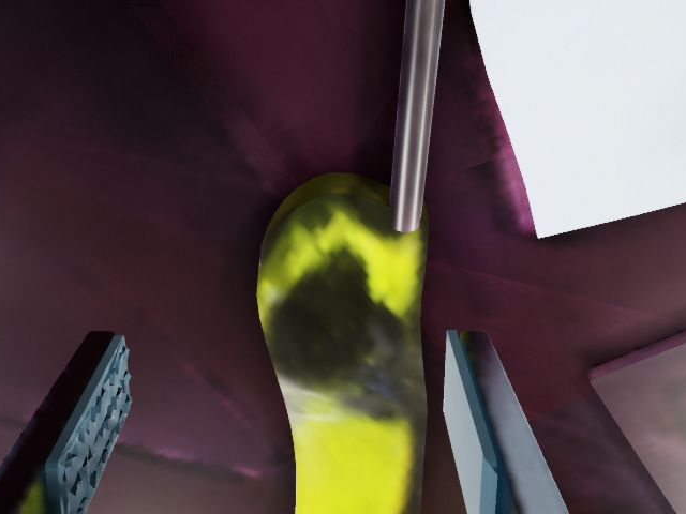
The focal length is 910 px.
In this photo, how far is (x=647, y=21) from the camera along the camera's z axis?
199 mm

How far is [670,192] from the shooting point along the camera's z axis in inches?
8.88

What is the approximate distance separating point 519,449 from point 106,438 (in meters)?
0.083

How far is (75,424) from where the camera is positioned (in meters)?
0.162

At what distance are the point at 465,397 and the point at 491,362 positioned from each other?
0.053 ft

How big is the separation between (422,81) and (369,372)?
0.273 feet

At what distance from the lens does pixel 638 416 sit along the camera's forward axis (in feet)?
0.884

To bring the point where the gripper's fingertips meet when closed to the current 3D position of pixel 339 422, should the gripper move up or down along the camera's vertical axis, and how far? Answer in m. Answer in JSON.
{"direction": "down", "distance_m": 0.022}

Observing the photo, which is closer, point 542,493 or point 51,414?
point 542,493

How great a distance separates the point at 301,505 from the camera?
0.286m

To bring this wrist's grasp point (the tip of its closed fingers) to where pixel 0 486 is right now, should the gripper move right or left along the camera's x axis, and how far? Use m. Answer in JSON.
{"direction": "left", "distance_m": 0.042}

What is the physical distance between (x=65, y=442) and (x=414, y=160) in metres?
0.098

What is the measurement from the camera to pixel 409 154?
0.678 feet

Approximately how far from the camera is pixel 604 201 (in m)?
0.227

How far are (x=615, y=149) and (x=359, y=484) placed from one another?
0.127 m

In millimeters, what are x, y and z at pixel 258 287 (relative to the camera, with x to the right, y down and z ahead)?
(-21, 8, 228)

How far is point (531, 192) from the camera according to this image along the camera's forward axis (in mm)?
225

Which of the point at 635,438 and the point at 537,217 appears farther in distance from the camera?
the point at 635,438

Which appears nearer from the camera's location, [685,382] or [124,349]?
[124,349]

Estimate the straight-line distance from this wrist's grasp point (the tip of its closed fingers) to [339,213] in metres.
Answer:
0.040

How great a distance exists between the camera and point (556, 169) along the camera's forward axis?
0.221 m

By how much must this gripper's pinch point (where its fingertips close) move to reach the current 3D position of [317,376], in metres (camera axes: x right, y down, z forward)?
(0.005, 0.006, 0.040)

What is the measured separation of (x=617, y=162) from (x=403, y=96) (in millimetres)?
58

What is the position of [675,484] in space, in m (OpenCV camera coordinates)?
(0.105, 0.072, 0.289)

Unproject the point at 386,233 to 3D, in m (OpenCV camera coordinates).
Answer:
(0.011, -0.006, 0.221)

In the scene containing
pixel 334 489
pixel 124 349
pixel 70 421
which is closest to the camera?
pixel 70 421

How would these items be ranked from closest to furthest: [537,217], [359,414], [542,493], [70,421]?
1. [542,493]
2. [70,421]
3. [537,217]
4. [359,414]
